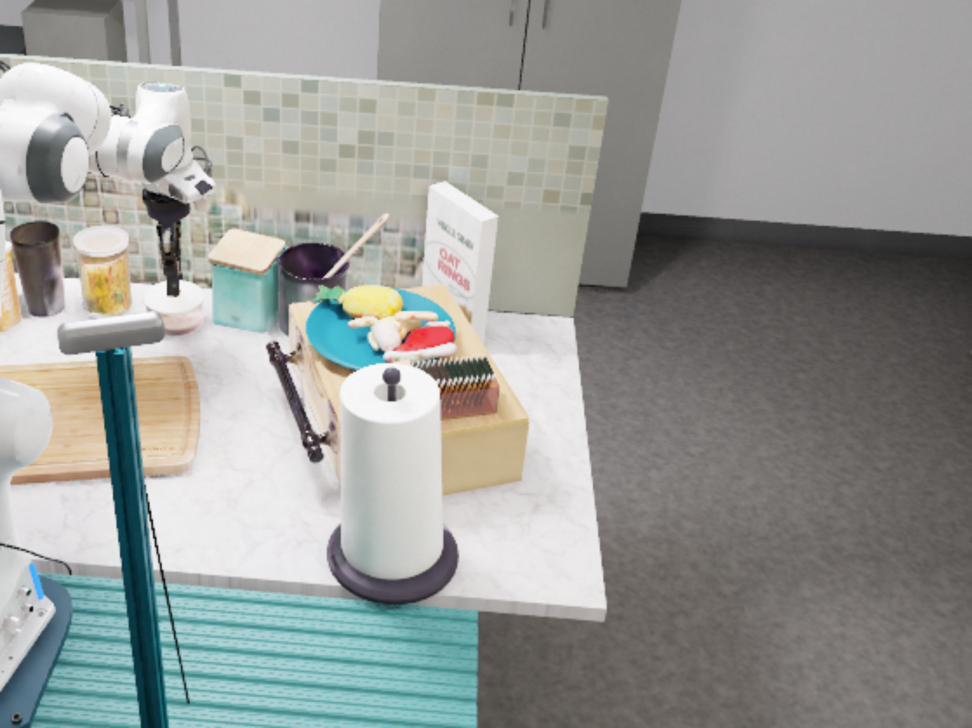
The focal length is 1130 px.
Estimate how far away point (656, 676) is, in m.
2.584
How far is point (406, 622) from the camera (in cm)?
159.2
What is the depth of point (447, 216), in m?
2.069
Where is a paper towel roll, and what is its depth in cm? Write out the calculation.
Position in the image: (383, 513)
Edge pixels: (341, 472), (441, 471)
Apparent size = √((441 - 341)² + (472 - 471)²) = 100 px
Actual size ≈ 14.1 cm
Depth = focal length · actual size / apparent size = 1130 · 14.1 / 100 = 159.3 cm
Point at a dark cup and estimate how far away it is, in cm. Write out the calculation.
Position in the image: (46, 264)
Edge pixels: (34, 220), (41, 317)
Apparent size = √((41 - 34)² + (317 - 220)²) = 97 px
Actual size ≈ 18.6 cm
Depth = focal length · actual size / apparent size = 1130 · 18.6 / 97 = 216.7 cm
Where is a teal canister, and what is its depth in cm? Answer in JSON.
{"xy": [246, 294], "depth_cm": 211.4}
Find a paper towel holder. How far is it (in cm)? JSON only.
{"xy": [339, 563], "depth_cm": 164.8}
